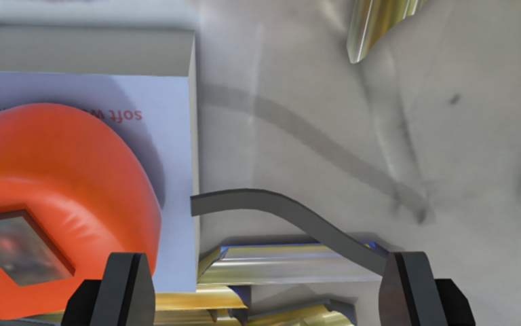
**Question:** Should the jaws be shifted right to match up with the spot at pixel x=382, y=116? Format: JSON
**Answer:** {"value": true}

**Question:** How far away from the viewer does the spot at pixel x=266, y=180 sit, in centimetres? Format: JSON
**Answer:** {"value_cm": 25}

**Question:** Distance the end effector must still advance to come level with the spot at pixel x=25, y=194, in centimetres? Format: JSON
**Answer:** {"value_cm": 4}

**Question:** What distance along the pointing axis separates the jaws from the spot at pixel x=382, y=116, in centimetres? Format: JSON
**Answer:** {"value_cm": 11}

**Question:** teleop check: sideways distance from claw to the spot at pixel x=25, y=194, in centimetres? Format: JSON Count right as positive.
**Answer:** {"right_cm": -7}

